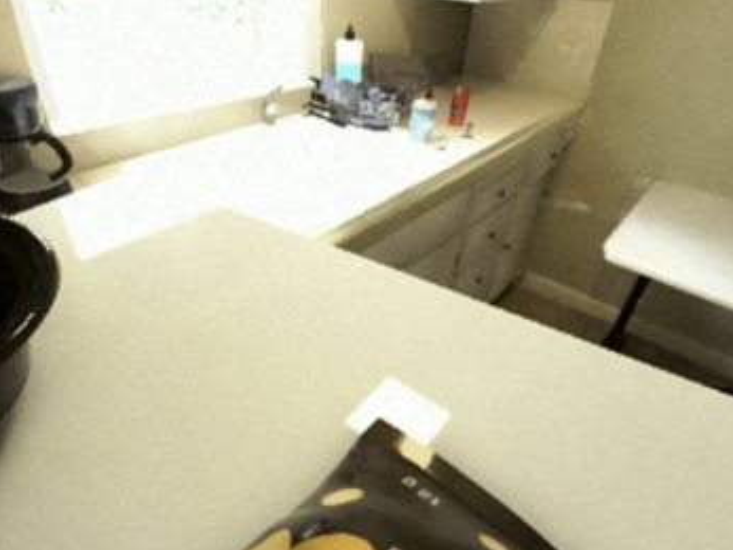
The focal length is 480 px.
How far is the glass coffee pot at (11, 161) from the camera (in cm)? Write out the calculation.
Physical size ~ 10.4 cm
Opposite edges: (23, 135), (31, 192)
Size in the image = sqrt((31 - 23)**2 + (192 - 135)**2) = 58 px
Depth = focal length * physical size / size in the image = 480 * 10.4 / 58 = 86.1 cm
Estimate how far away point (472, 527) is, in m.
0.16
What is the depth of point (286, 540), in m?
0.14
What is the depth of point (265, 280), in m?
0.31
